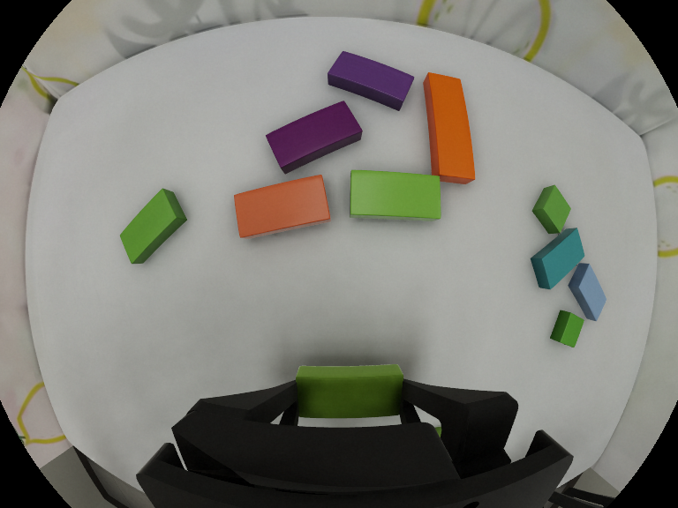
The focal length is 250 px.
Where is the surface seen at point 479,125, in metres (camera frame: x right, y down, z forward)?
(0.113, -0.103, 0.165)

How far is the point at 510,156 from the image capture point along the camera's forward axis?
0.17m

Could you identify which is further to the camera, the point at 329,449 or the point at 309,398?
the point at 309,398

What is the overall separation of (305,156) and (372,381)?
136 mm

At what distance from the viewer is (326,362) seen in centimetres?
16.6

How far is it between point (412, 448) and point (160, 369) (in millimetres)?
216

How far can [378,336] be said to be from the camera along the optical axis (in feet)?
0.54

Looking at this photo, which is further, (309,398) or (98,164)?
(98,164)

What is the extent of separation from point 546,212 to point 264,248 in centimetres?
21.4

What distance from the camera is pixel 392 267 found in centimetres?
16.5

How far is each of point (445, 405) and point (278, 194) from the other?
0.455ft

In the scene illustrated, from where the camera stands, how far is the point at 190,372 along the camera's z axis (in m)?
0.17

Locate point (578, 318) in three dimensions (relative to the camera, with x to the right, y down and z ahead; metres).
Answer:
(0.215, 0.058, 0.151)

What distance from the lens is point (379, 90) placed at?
149 mm

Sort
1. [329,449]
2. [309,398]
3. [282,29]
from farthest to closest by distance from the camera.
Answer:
[282,29], [309,398], [329,449]

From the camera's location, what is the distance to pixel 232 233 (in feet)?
0.54

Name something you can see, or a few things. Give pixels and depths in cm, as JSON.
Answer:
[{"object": "green block", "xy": [324, 384], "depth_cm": 11.8}, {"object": "orange block", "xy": [442, 101], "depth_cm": 14.9}, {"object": "teal block", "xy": [570, 248], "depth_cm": 15.0}, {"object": "purple block", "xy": [350, 74], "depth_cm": 14.9}]

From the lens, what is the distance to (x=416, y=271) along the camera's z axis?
16.5cm
